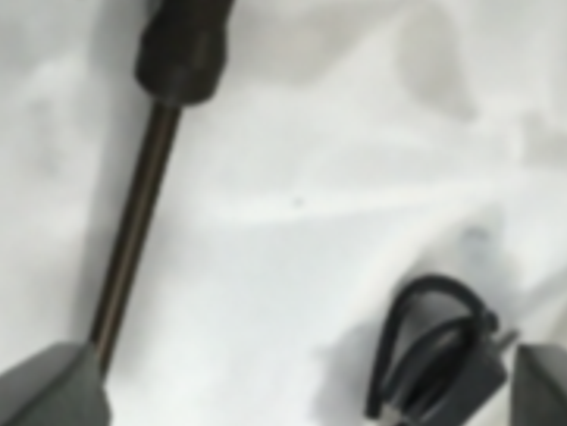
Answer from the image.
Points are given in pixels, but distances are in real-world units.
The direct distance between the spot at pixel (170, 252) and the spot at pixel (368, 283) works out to four centimetres.
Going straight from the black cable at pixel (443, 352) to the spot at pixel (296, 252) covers four centimetres.
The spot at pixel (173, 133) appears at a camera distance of twenty-five centimetres.
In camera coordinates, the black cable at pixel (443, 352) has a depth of twenty-eight centimetres.
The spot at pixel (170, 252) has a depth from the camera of twenty-seven centimetres.
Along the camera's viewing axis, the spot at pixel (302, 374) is twenty-nine centimetres out.
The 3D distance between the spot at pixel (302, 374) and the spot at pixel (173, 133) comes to seven centimetres.
